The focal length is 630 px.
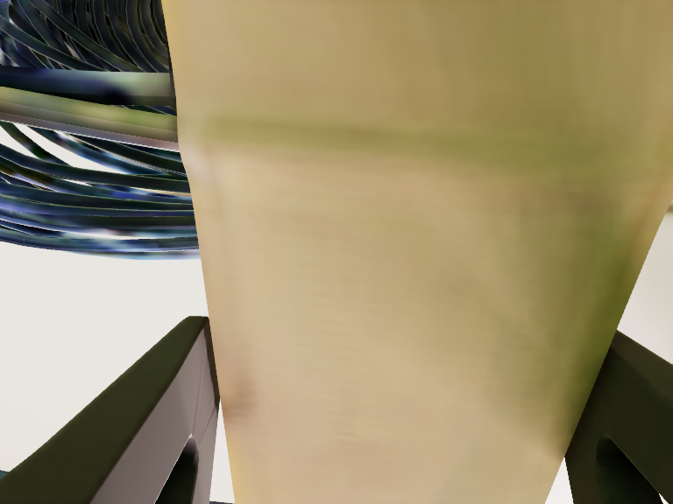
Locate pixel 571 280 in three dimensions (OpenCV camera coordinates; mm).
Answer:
(24, 3, 63)

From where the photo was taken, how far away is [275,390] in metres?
0.079

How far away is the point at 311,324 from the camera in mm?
72

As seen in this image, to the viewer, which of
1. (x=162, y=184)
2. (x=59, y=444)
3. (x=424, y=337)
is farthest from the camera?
(x=162, y=184)

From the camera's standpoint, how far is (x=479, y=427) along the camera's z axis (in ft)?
0.259

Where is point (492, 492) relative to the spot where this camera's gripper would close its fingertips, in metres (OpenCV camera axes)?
(0.015, 0.020, 0.003)

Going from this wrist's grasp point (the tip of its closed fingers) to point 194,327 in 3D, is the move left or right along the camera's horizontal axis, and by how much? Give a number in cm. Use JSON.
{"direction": "left", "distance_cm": 2.4}

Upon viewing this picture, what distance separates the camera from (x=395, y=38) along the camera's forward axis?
5.0 cm

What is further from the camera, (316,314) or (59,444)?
(316,314)

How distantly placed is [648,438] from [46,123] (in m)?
0.066

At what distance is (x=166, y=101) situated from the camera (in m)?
0.061

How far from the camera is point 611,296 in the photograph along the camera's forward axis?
0.208 feet

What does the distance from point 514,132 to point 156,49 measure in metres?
0.187

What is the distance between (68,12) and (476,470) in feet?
0.641

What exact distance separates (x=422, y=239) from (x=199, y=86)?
0.084ft

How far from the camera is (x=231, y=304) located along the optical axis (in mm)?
72

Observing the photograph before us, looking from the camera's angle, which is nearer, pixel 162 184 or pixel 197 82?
pixel 197 82

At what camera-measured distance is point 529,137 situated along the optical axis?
0.054m

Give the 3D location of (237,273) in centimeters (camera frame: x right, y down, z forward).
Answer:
(-1.1, 0.2, 6.9)

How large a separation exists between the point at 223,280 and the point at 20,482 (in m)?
0.030

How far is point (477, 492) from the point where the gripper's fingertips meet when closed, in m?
0.024

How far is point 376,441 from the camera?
0.083m

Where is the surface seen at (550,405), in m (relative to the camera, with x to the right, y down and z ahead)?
(0.026, 0.018, 0.075)

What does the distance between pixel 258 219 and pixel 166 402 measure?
20 millimetres

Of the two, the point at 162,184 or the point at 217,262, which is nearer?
the point at 217,262

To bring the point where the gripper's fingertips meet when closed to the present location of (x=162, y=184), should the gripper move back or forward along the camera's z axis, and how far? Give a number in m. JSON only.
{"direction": "forward", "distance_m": 0.096}

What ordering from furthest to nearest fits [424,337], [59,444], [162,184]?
[162,184] > [424,337] > [59,444]
